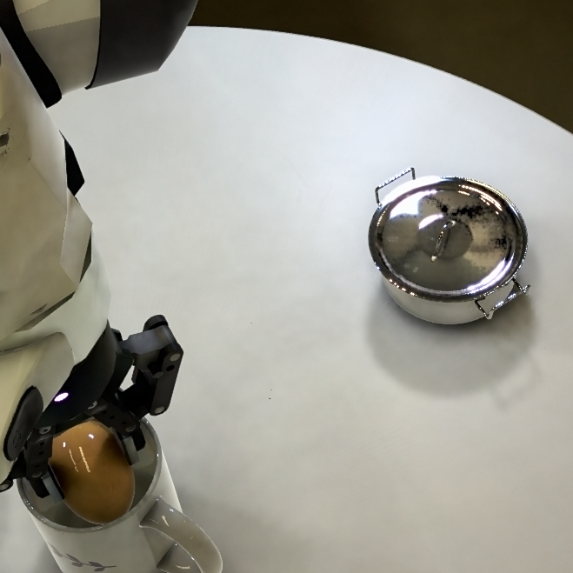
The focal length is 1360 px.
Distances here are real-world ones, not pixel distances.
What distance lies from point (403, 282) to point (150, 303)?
17.6 cm

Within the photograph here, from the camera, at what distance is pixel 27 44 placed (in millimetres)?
552

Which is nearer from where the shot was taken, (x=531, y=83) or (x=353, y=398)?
(x=353, y=398)

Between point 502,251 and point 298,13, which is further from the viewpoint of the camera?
point 298,13

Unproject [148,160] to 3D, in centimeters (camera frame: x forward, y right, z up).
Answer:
(99.0, -10.1, 9.2)

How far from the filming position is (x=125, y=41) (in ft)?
1.867

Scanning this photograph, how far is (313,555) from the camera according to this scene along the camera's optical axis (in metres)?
0.816

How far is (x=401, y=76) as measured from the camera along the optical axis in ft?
3.338

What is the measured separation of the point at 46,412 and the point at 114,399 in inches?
3.36

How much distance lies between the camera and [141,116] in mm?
1013

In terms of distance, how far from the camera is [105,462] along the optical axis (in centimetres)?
75.6

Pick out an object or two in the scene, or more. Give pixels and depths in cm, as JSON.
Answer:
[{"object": "brown egg", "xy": [96, 480], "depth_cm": 75.1}, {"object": "low steel pot", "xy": [429, 314], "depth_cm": 88.5}, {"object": "lid", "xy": [478, 239], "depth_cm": 88.4}]

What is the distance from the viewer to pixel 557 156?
0.967m

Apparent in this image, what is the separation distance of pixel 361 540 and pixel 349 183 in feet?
0.884

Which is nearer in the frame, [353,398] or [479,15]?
[353,398]

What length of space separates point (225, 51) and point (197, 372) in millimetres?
282

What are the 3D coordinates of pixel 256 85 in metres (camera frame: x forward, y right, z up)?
(1.022, -0.022, 0.151)

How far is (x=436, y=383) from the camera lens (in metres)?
0.874
